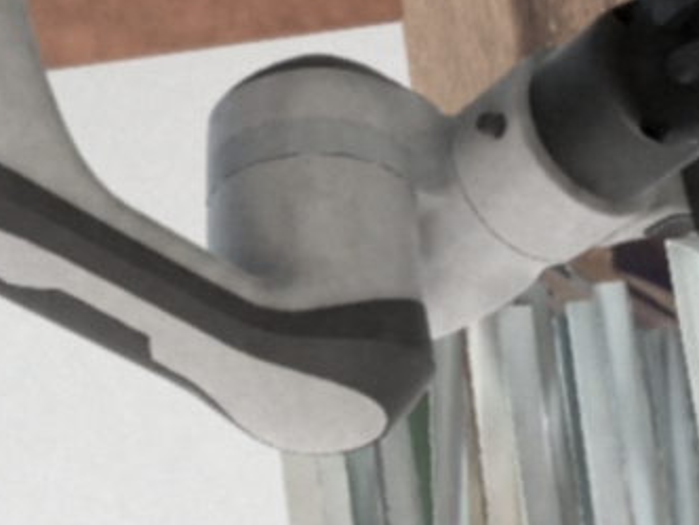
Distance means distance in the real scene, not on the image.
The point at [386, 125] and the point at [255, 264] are 3.7 inches apart.
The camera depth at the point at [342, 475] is 54.9 inches.
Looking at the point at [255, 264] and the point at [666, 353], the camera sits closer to the point at [255, 264].
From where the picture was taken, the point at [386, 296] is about 28.7 inches away.
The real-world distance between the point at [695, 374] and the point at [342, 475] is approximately 13.2 inches.
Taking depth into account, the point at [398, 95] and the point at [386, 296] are 4.5 inches apart.
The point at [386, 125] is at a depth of 30.6 inches.
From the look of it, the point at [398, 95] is 31.4 inches from the camera.
